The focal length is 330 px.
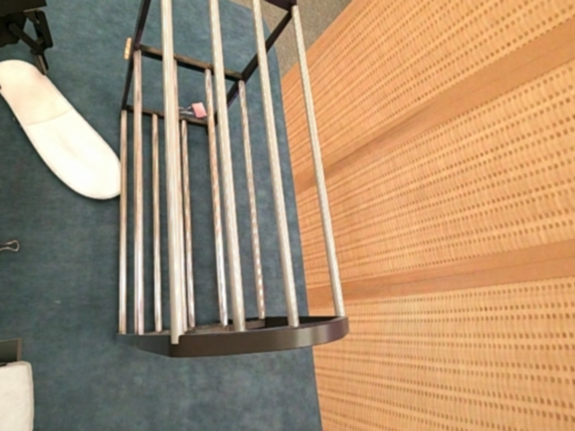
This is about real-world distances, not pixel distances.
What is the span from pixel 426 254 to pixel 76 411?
0.797 metres

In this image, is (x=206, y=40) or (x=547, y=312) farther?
(x=206, y=40)

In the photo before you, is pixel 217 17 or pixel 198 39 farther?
pixel 198 39

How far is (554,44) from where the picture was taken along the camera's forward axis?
0.632 meters

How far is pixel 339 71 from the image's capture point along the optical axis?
0.974 meters

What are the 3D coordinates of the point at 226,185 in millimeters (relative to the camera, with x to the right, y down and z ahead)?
(-57, -28, 303)

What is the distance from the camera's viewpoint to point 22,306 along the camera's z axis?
465 mm

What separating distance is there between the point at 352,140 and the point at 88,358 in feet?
2.834

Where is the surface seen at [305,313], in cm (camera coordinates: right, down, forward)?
(3.8, 21.9, 73.9)

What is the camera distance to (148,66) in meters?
0.691

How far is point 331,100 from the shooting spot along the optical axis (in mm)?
1027

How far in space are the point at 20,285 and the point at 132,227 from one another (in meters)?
0.184

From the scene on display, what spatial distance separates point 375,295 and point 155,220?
68.2 centimetres

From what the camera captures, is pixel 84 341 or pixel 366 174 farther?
pixel 366 174

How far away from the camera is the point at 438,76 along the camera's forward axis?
0.791 metres

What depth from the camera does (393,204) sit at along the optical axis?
937 mm

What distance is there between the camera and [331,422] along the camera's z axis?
0.996 metres

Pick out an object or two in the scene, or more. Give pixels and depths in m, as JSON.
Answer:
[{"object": "white footwear", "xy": [44, 106], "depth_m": 0.550}, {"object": "shoe rack", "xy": [284, 338], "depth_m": 0.230}]
